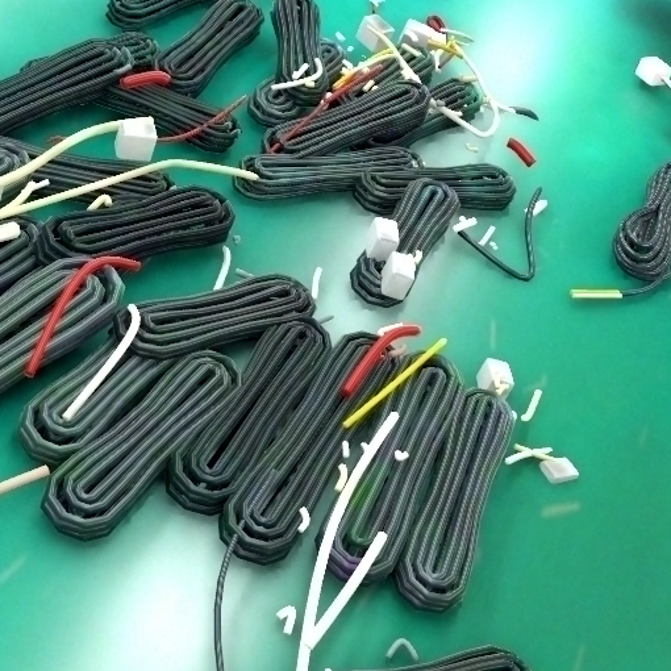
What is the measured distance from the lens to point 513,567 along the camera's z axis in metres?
0.800

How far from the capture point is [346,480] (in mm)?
776

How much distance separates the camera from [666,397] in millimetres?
939

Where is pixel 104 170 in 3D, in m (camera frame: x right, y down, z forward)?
(-0.128, -0.091, 0.880)

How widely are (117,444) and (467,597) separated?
0.182 metres

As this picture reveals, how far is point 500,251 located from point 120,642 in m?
0.398

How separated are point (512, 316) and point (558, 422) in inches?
3.21

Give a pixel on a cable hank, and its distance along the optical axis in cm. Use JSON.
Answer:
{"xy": [472, 476], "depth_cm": 80.7}

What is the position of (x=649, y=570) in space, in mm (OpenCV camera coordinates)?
(158, 118, 833)

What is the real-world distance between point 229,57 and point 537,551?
39.2 centimetres

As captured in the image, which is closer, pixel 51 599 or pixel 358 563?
pixel 51 599

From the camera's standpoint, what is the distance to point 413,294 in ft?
3.039

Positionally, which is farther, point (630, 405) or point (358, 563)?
point (630, 405)

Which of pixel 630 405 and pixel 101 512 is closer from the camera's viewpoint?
pixel 101 512

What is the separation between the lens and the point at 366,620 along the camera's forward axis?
0.744 metres

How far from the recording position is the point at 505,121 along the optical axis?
3.594ft

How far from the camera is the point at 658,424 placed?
3.015ft

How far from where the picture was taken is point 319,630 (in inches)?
27.41
